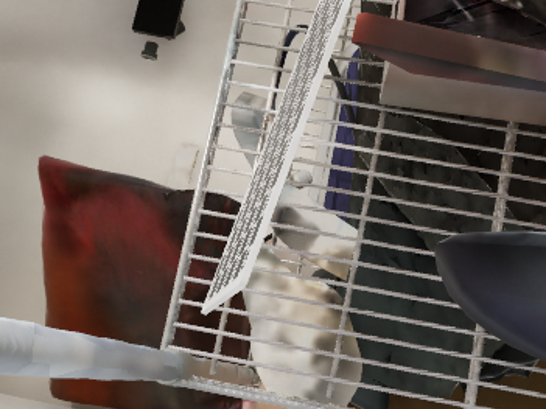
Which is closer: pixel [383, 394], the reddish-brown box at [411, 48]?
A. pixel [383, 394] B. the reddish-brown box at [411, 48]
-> B.
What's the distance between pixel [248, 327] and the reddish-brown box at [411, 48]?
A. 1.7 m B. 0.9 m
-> B.
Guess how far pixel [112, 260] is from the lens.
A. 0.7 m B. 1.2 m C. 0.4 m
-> B.
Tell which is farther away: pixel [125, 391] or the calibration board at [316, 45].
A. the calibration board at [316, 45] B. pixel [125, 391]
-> B.
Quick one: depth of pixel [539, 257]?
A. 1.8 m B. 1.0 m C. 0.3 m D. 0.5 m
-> D.
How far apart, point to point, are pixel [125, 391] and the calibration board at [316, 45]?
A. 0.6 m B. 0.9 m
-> B.
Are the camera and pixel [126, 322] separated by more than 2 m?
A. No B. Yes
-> A.
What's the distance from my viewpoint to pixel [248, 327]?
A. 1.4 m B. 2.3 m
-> A.
